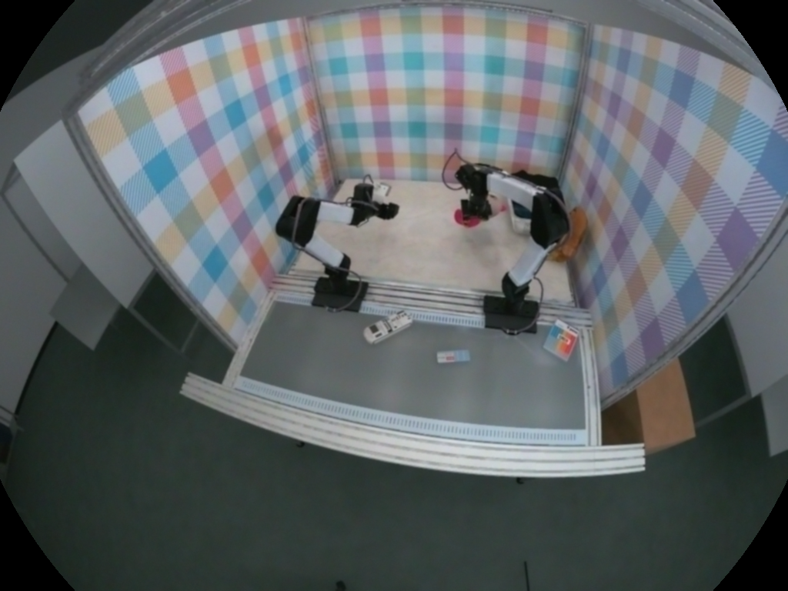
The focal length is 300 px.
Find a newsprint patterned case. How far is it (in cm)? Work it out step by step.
Location: (405, 318)
Opposite edges: (364, 338), (410, 315)
Span in the image = sqrt((410 - 364)^2 + (338 - 315)^2) = 51 px
Physical span ≈ 16.6 cm
Depth = focal length * physical span / span in the image = 300 * 16.6 / 51 = 97.6 cm
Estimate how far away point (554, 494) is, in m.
1.17
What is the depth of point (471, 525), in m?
1.14
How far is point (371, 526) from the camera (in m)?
1.18
